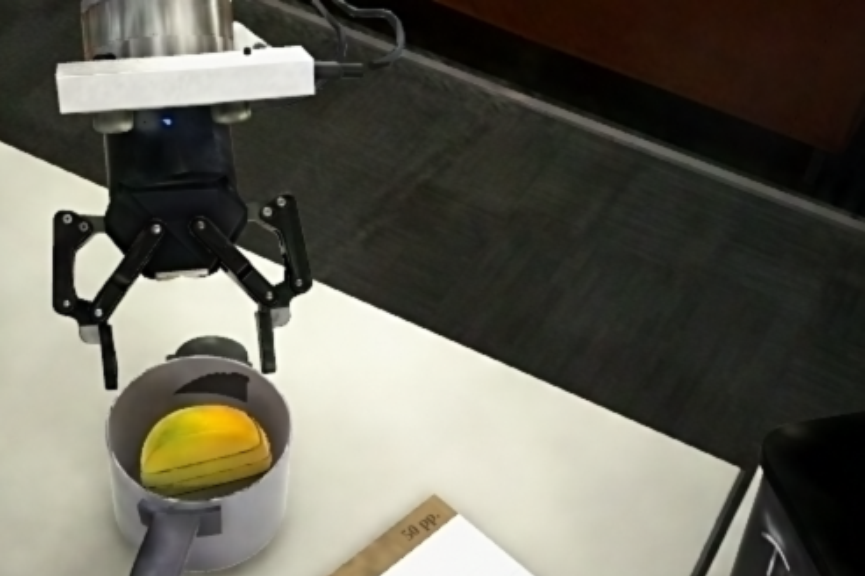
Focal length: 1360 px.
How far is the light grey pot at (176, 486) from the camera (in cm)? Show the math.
True size ~ 11.0 cm
Opposite edges: (112, 490), (287, 480)
Size in the image = sqrt((287 - 112)**2 + (490 - 480)**2) = 175 px
Distance from the camera = focal length * true size / size in the image = 1360 * 11.0 / 175 = 85.5 cm
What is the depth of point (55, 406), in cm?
97.0
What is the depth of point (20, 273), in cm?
105.9
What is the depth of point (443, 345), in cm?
102.4
